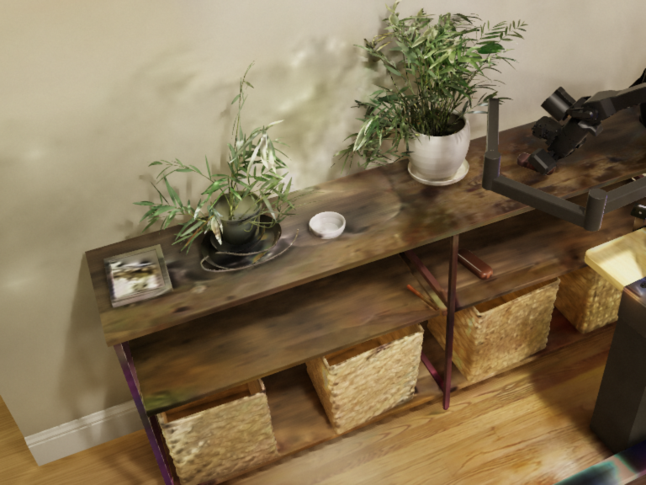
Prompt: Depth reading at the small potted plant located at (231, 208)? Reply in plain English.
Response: Around 181 centimetres.

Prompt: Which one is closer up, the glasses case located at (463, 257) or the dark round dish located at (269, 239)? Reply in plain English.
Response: The dark round dish sits closer.

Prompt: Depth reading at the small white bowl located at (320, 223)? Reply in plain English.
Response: I'd say 194 centimetres.

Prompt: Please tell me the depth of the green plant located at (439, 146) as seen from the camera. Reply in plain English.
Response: Somewhere near 194 centimetres.

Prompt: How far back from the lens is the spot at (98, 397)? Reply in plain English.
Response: 227 centimetres from the camera.

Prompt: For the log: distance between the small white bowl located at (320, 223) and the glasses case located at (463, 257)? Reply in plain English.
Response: It's about 53 centimetres.

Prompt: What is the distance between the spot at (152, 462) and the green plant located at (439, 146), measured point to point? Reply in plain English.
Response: It comes to 133 centimetres.

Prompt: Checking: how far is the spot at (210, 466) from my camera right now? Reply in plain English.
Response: Close to 211 centimetres.

